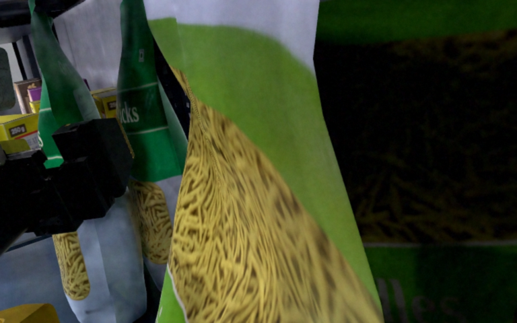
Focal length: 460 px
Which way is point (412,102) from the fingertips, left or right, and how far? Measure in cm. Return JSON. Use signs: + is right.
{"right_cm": 4}
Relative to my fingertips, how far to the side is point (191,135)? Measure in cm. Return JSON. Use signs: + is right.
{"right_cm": -4}
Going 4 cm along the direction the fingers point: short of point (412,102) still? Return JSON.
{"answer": true}
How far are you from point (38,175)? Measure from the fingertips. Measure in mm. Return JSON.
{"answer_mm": 255}
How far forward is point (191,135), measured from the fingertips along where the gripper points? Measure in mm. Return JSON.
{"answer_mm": 124}
